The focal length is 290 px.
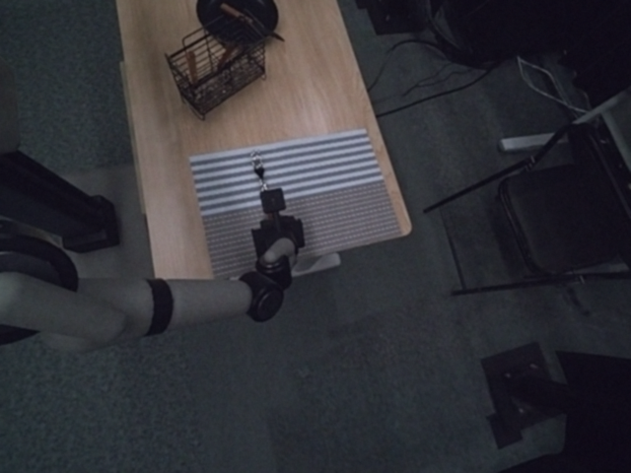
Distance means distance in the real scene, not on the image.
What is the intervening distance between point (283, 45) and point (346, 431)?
1341 mm

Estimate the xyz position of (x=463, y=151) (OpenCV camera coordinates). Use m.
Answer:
(0.783, -0.450, 1.556)

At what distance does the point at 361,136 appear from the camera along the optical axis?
77.8 centimetres

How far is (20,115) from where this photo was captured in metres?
1.242

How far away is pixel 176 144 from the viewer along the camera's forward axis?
2.282 ft

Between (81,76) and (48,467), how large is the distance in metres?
1.538

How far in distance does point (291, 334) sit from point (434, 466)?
763 mm

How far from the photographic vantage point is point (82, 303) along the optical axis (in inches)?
9.59

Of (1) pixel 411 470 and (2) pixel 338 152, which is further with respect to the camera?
(1) pixel 411 470

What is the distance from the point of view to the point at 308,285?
4.129ft

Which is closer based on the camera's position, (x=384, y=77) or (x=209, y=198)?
(x=209, y=198)

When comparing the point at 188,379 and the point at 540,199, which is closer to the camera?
the point at 540,199

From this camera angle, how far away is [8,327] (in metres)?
0.221

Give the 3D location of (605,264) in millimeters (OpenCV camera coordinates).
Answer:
(1431, 138, 1453)

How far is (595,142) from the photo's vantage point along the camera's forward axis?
0.698m

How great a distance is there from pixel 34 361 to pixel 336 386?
1.101m

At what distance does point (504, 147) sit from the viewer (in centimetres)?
153.9
